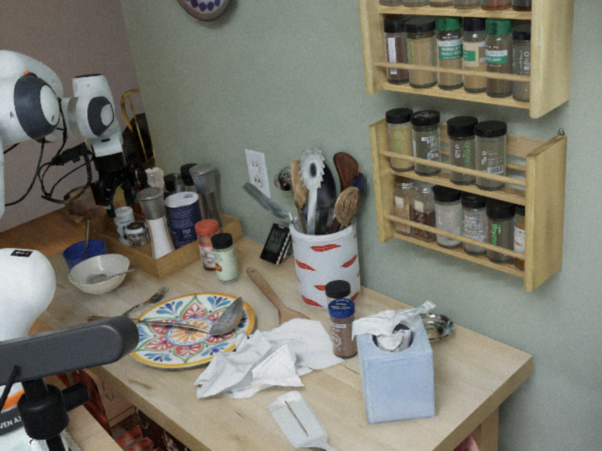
Find how much deeper point (94, 247) is than point (15, 443) in this image.
Answer: 0.73 m
Guess how far the blue tissue box seen at (382, 366) is from the lens.
Answer: 1.13 m
How far is the white grinder seen at (158, 229) from where the picture was taken?
Answer: 1.70 m
Where along the depth axis is point (174, 284), counting from the camera?
Answer: 1.68 m
I need to know which is nearer the camera, the wooden spice shelf seen at (539, 210) or the white crumpled paper towel seen at (285, 348).
Answer: The wooden spice shelf
Estimate depth: point (410, 174).
Answer: 1.26 m
Which object, point (257, 235) or point (523, 412), has more distance to the camera?
Answer: Point (257, 235)
Estimate the distance that separates the white crumpled paper towel seen at (285, 348) and the wooden spice shelf seen at (539, 210).
Answer: 0.51 m
